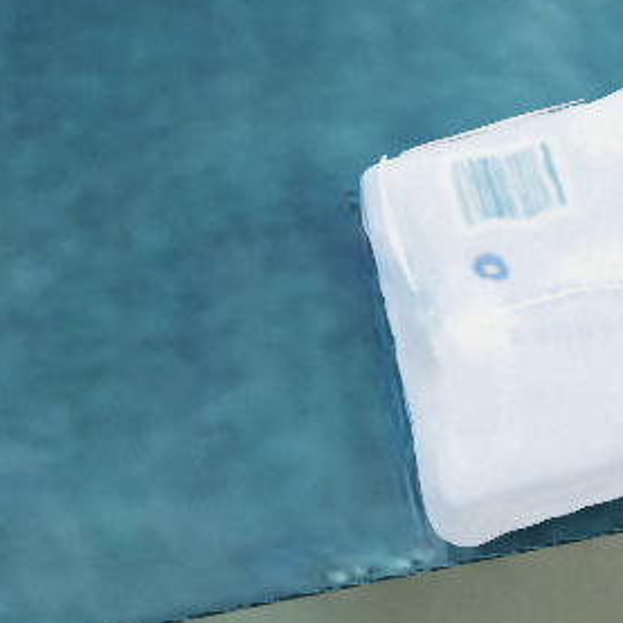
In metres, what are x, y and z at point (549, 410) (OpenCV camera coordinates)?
(0.069, 0.028, 0.321)

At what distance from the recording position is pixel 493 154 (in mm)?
348

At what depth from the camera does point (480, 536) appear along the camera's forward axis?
1.188 ft

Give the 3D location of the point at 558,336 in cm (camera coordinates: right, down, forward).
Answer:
(7.3, 0.7, 32.7)

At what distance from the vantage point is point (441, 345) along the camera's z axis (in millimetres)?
331

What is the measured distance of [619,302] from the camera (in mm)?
328

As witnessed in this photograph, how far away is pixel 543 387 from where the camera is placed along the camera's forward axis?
1.058ft

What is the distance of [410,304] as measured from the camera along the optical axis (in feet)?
1.106

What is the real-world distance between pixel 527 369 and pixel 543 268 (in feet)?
0.104

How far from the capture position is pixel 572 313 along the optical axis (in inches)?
12.89

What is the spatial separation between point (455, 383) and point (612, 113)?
0.328 feet

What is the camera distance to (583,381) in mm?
322

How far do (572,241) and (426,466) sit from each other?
0.263ft

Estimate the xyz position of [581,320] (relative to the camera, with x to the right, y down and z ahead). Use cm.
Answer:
(7.9, 0.3, 32.7)

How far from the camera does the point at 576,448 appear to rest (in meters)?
0.317
